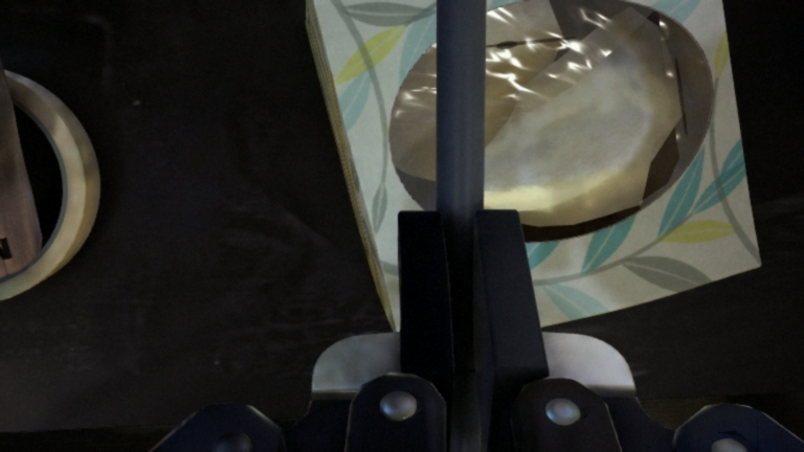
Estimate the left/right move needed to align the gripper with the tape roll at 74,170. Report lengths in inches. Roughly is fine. Around 5 inches left.
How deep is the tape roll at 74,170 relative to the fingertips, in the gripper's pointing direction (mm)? Close to 155 millimeters.
